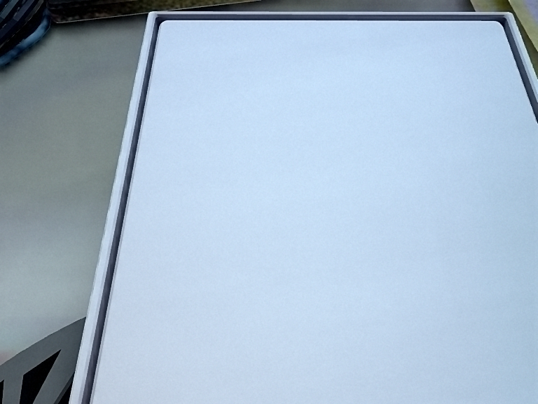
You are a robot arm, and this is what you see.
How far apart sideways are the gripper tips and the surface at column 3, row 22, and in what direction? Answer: 0.099 metres to the left
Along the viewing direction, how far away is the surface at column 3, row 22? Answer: Roughly 0.196 metres
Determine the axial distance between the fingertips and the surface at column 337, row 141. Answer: Roughly 0.017 metres
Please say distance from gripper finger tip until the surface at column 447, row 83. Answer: Roughly 0.054 metres
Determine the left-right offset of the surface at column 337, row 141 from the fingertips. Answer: 0.001 metres to the right
